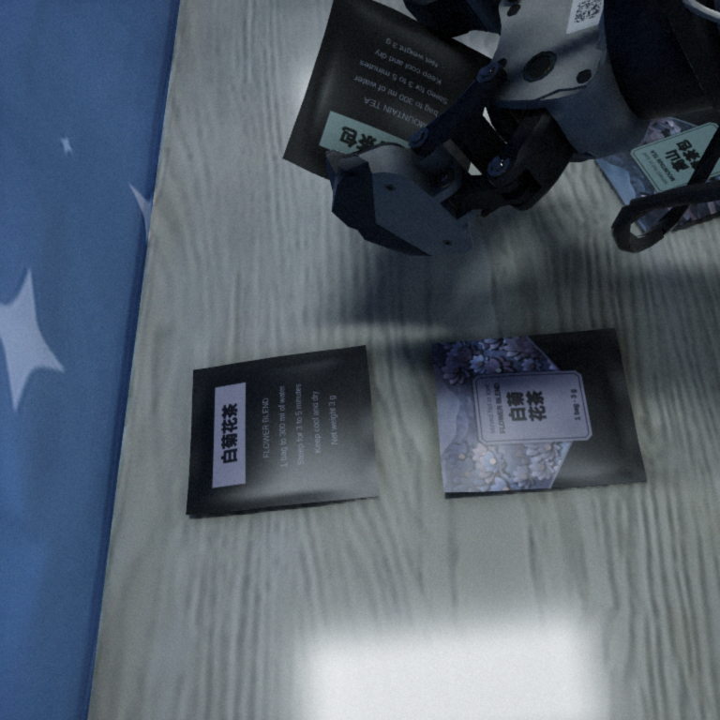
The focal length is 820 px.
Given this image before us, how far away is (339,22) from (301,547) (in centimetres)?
23.1

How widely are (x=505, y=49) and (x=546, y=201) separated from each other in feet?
0.528

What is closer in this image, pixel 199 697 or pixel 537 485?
pixel 199 697

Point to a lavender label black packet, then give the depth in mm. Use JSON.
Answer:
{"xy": [500, 416], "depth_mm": 380}

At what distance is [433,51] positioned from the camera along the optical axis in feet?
1.213

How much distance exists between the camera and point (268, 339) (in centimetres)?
42.6

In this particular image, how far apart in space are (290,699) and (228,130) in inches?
13.21

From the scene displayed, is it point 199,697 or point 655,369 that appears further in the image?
point 655,369

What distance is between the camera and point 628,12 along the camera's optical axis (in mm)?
262

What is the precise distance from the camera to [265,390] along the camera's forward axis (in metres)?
0.403

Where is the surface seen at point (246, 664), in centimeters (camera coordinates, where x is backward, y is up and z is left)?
(-34.3, -12.7, 4.7)

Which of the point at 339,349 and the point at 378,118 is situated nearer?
the point at 378,118

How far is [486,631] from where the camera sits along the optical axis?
338mm

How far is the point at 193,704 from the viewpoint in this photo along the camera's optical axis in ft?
1.106

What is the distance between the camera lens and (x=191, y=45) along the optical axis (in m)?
0.559

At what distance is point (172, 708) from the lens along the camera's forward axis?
33.7 centimetres

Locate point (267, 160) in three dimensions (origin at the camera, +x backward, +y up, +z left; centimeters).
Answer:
(-49.4, 11.9, 5.5)

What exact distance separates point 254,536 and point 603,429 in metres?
0.165
